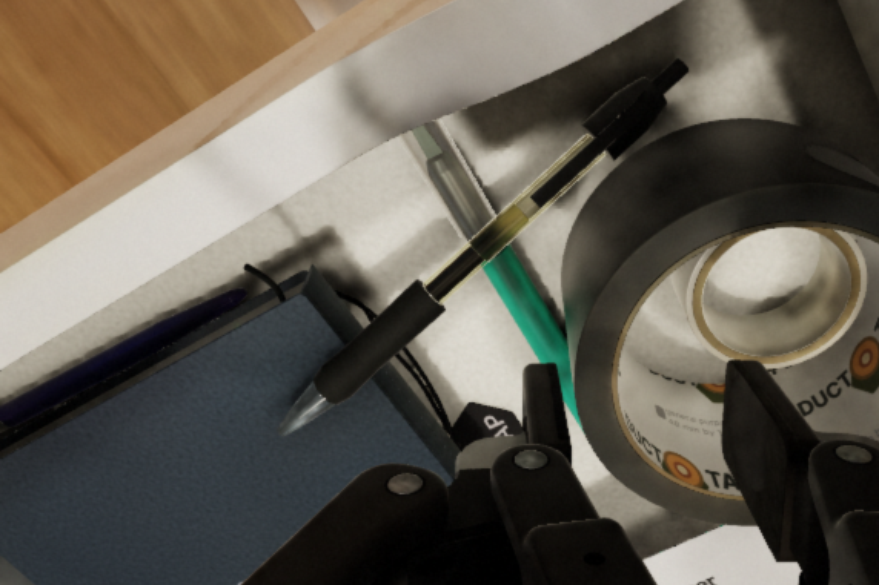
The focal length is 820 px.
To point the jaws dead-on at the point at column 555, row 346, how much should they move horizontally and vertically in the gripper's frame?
0.5 inches to the left / 0.6 inches down.
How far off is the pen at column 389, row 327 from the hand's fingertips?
2.8 inches.
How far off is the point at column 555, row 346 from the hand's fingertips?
2.8 inches.
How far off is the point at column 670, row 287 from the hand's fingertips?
3.2 inches.
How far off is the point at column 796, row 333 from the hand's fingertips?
3.4 inches.
